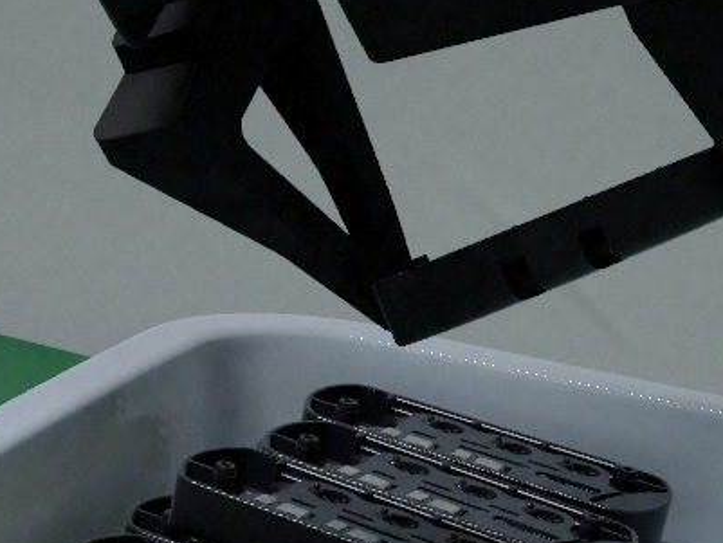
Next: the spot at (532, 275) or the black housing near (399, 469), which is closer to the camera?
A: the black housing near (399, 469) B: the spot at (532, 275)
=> B
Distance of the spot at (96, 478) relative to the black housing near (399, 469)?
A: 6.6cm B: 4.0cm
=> A
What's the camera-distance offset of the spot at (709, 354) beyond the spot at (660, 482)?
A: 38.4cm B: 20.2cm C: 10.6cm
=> B
